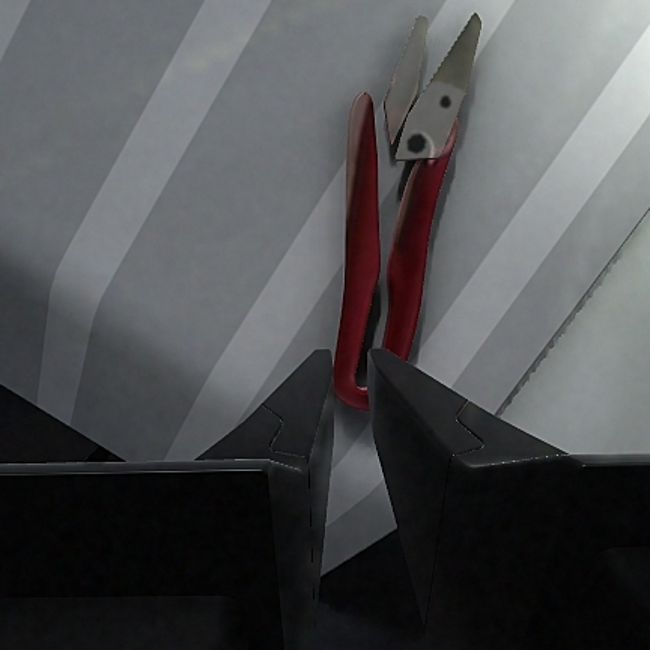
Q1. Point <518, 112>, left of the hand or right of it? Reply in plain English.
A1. In this image, point <518, 112> sits on the gripper's right.

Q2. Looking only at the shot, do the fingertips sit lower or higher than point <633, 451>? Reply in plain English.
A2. In the shot, the fingertips appear higher than point <633, 451>.

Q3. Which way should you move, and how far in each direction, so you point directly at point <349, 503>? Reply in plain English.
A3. In its own frame, the gripper should go toward point <349, 503> by 6 mm right and 73 mm down.

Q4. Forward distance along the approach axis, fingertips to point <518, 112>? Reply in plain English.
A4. In the pointing direction, the distance still to close between the jaws and point <518, 112> is 61 mm.

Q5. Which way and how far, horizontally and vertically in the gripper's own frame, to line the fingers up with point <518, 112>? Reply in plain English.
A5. In the gripper frame, pointing the fingers straight at point <518, 112> calls for a shift of 54 mm right and 56 mm up.

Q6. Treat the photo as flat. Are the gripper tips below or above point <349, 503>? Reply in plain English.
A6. The gripper tips appear above point <349, 503> in the photo.

